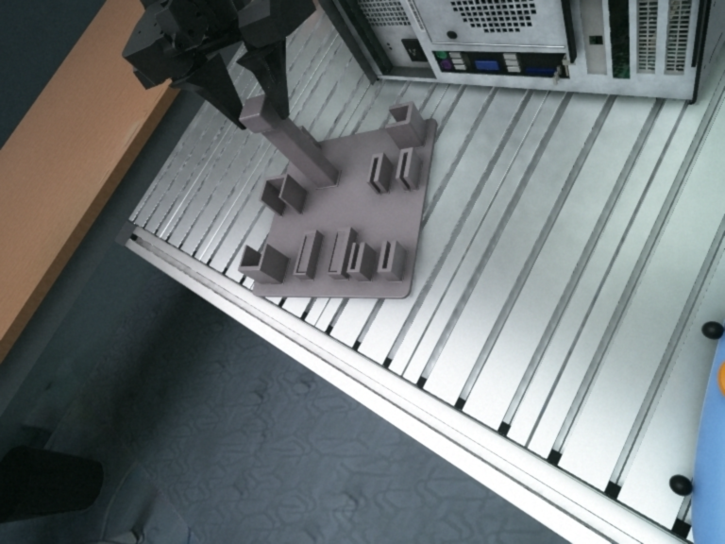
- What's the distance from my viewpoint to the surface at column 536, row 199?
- About 41.7cm.
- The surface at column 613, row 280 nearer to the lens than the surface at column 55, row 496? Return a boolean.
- True
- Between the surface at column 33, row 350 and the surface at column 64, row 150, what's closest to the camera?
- The surface at column 33, row 350.
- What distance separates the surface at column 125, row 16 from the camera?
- About 129.1cm.
